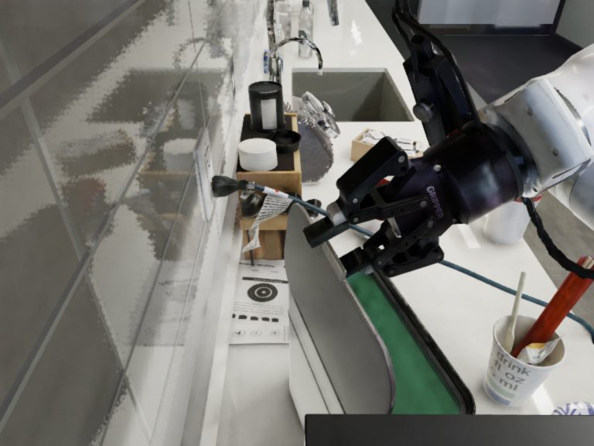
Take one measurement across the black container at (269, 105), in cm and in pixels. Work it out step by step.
Real size ≈ 6.7 cm
Edges: (249, 108), (283, 105)
Apparent size = √((283 − 249)² + (108 − 105)²) = 34 px
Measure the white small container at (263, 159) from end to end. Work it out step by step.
Real size ≈ 6.2 cm
Edges: (239, 156), (275, 153)
Apparent size = √((275 − 239)² + (156 − 153)²) = 36 px
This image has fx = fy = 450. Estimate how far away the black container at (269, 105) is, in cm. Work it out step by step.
Depth = focal length × real size ÷ apparent size = 450 × 6.7 ÷ 34 = 88.7 cm
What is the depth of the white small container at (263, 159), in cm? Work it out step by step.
Depth = focal length × real size ÷ apparent size = 450 × 6.2 ÷ 36 = 77.5 cm
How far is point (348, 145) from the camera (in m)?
1.285
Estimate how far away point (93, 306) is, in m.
0.279
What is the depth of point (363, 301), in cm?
60.4
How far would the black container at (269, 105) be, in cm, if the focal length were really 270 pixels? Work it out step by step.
Depth = focal length × real size ÷ apparent size = 270 × 6.7 ÷ 34 = 53.2 cm
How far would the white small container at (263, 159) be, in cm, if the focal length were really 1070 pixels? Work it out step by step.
Depth = focal length × real size ÷ apparent size = 1070 × 6.2 ÷ 36 = 184.3 cm
